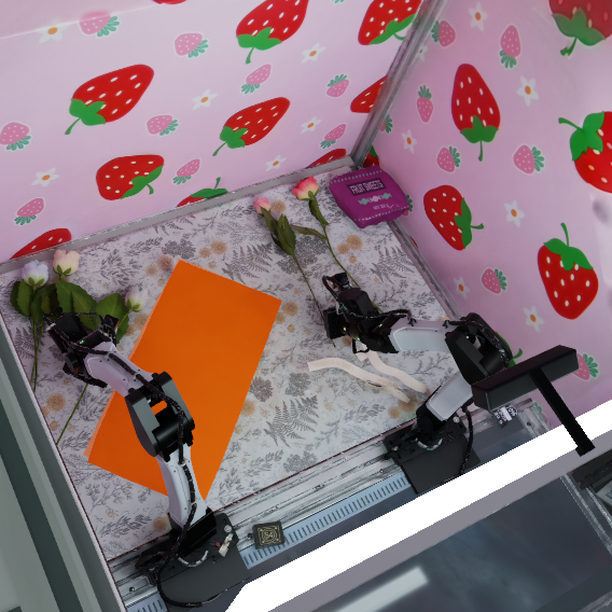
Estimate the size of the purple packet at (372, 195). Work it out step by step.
True size ≈ 17.5 cm
Endpoints: (337, 205), (400, 188)
Apparent size = √((400 - 337)² + (205 - 188)²) = 65 px
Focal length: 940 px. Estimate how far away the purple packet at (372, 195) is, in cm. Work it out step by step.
Depth = focal length · true size / apparent size = 940 · 17.5 / 65 = 253.1 cm
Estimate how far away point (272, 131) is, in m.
2.364
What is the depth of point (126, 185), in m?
2.249
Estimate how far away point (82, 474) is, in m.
1.989
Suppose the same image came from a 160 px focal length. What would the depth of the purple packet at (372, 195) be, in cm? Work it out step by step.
Depth = focal length · true size / apparent size = 160 · 17.5 / 65 = 43.1 cm
